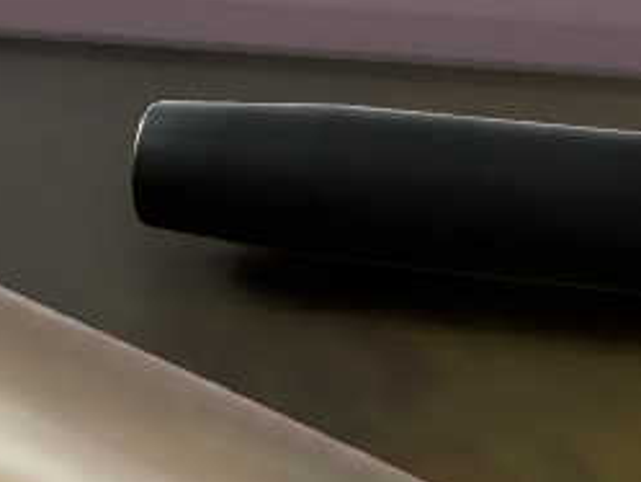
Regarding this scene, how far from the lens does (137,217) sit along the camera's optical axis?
0.65 m

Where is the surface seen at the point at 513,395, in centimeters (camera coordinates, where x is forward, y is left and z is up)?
(61.5, -1.5, -1.2)

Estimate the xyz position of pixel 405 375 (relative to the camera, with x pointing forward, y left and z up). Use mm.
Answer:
(619, -7, -11)

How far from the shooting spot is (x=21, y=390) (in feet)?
1.81

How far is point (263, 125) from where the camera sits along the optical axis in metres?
0.63

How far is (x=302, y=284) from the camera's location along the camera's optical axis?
63.5 cm

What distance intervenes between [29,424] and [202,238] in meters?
0.10

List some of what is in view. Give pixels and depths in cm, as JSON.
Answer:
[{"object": "black marker cap", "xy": [485, 197], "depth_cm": 62.5}]

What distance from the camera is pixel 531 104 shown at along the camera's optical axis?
0.67 m

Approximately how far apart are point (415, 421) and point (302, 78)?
69mm

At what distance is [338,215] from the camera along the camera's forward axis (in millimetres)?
629

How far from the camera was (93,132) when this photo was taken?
66.5cm

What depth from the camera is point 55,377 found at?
0.55 m

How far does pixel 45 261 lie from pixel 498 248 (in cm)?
4.1
